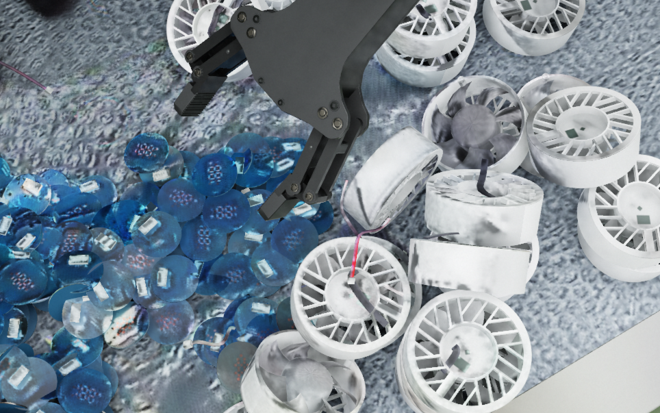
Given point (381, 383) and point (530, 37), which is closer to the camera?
point (381, 383)

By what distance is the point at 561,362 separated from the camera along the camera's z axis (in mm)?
623

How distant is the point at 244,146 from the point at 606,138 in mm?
252

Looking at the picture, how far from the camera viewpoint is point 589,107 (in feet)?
2.04

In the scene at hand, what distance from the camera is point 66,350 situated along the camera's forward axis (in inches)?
23.41

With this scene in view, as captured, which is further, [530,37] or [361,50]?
[530,37]

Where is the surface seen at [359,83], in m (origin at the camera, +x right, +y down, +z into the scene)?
(0.015, -0.064, 0.470)

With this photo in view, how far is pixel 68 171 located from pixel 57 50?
0.10 metres

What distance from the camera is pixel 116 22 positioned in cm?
69.7

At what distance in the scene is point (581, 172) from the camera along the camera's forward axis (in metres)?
0.60

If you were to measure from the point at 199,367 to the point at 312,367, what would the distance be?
85 mm

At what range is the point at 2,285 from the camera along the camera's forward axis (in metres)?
0.59

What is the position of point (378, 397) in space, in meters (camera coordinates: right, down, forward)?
(0.033, 0.128, 0.607)

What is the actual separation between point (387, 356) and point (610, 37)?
31.7cm

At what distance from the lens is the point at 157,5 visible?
704 millimetres

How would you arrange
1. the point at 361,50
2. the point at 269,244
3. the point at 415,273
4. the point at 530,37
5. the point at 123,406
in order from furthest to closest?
the point at 530,37 → the point at 269,244 → the point at 123,406 → the point at 415,273 → the point at 361,50

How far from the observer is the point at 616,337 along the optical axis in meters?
0.63
